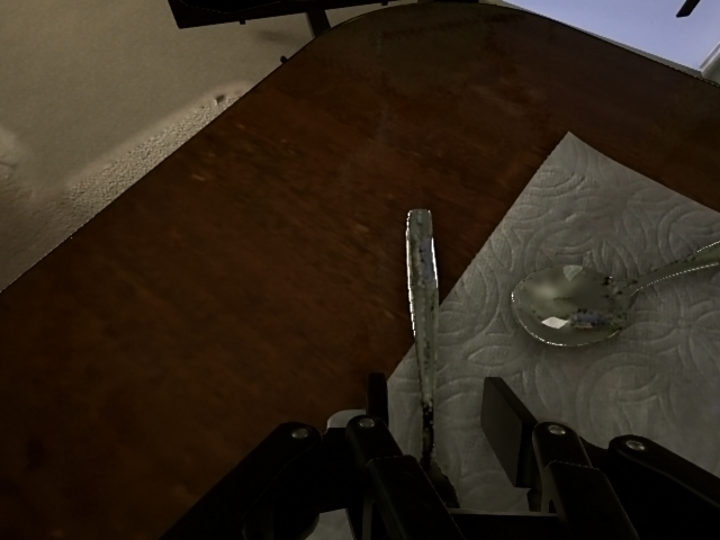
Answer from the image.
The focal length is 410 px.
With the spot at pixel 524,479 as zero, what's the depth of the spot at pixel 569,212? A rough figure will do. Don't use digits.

Ten centimetres.

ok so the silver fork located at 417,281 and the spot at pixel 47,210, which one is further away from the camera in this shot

The spot at pixel 47,210.

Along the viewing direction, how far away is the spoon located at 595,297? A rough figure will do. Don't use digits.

Twenty centimetres.

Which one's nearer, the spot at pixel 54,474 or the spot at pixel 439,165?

The spot at pixel 54,474.

